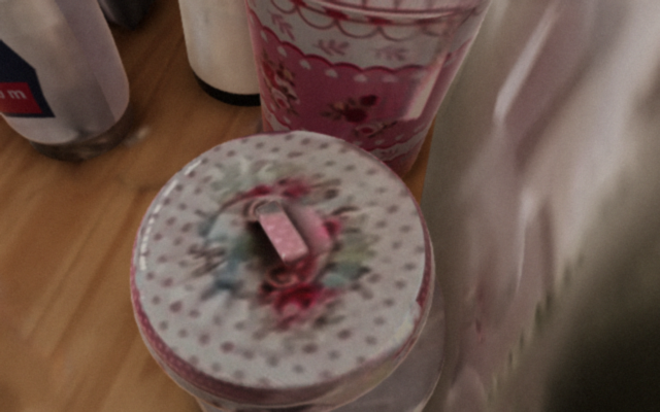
I need to know: is point column 166, row 368 nearer the camera than point column 43, row 60 is? Return a boolean.
Answer: true
What's the camera's distance to the small floral lidded canister seen at column 269, row 289 in cm?
Answer: 16.1
Can you tell how far point column 226, row 81 is from the camera in cm?
Answer: 34.6
i need the depth for point column 332, row 241
Measure in cm.
Answer: 17.1
Estimate how far from the lens point column 202, row 348 is. Measure in cm.
Answer: 15.2
